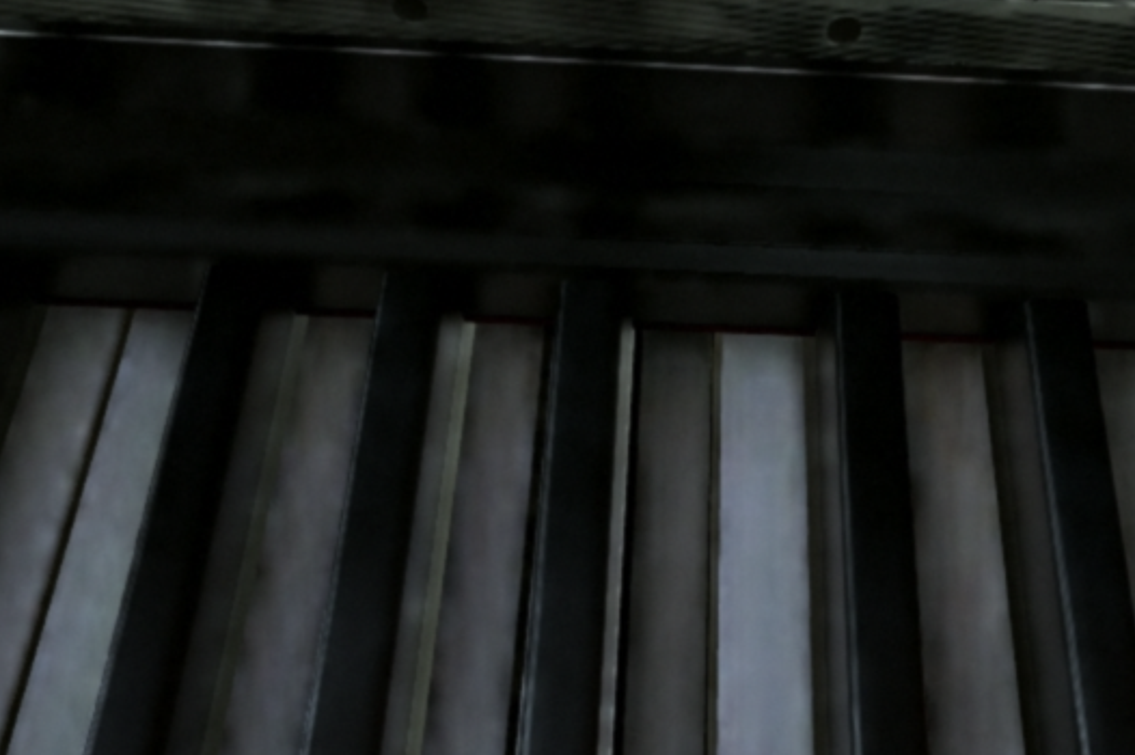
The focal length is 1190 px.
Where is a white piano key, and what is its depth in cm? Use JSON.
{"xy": [682, 432], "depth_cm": 18.7}
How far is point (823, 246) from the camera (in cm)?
17.6
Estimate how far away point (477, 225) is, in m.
0.17
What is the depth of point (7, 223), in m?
0.18
